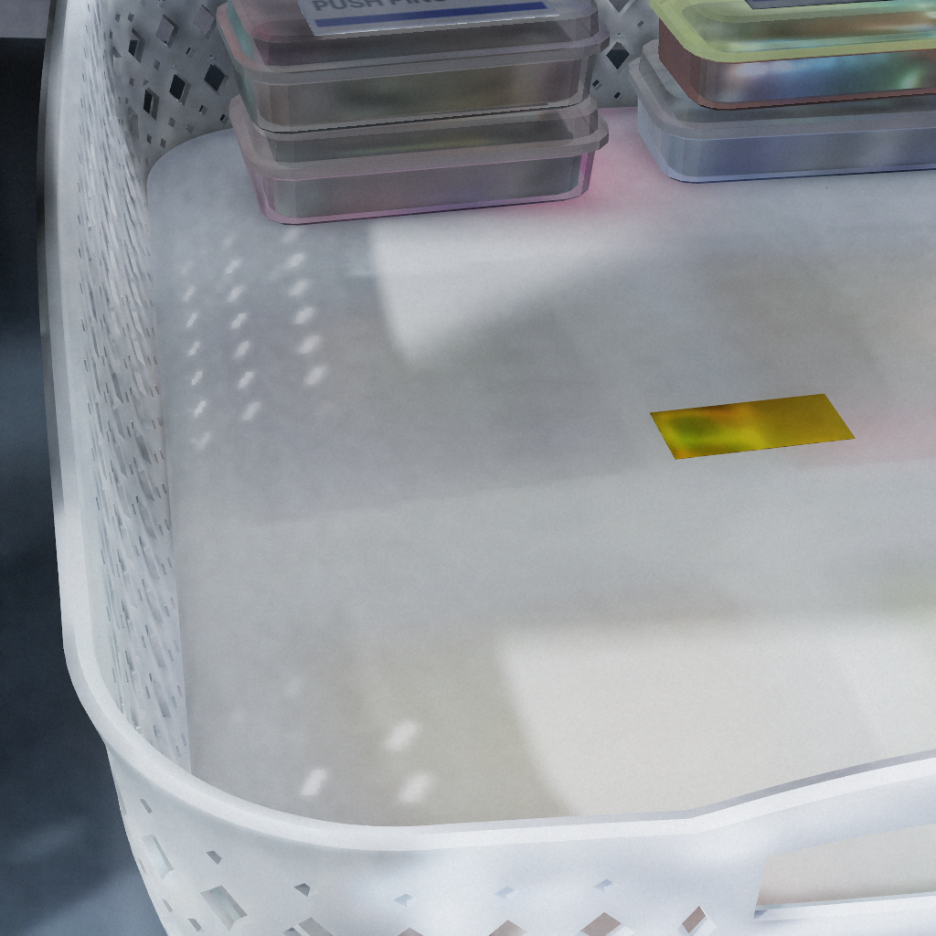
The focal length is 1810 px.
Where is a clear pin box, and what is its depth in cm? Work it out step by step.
Pixel: (541, 169)
Endpoints: (244, 160), (593, 158)
Span in pixels = √((593 − 244)² + (160 − 158)²) = 349 px
Physical span ≈ 8.8 cm
Distance from the camera = focal length × physical span / span in pixels = 1810 × 8.8 / 349 = 45.6 cm
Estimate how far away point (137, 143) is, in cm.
45.8
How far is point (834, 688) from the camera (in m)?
0.319
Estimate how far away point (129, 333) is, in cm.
37.0
